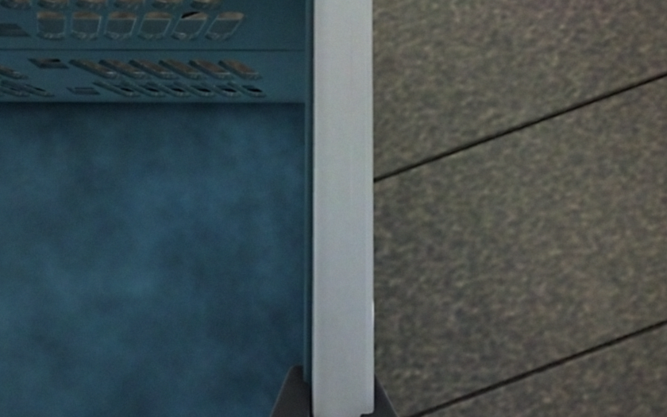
Q: Report the depth value at point column 656, row 410.
A: The depth is 26.4 cm.
Q: How far is point column 371, row 228 from point column 665, row 3?
A: 21.7 cm
Q: Camera distance of point column 665, row 3?
A: 27.7 cm from the camera.
Q: Say whether point column 371, row 228 sits closer to the lens than point column 480, row 68 does.
A: yes
Q: How much distance lies between point column 112, row 414 and point column 656, row 410, point to point?
A: Close to 19.5 cm.
Q: Find the depth of point column 55, row 229.
A: Around 25.8 cm.
Q: Compute the depth of point column 112, row 414 in camera coordinates.
A: I'd estimate 25.3 cm.
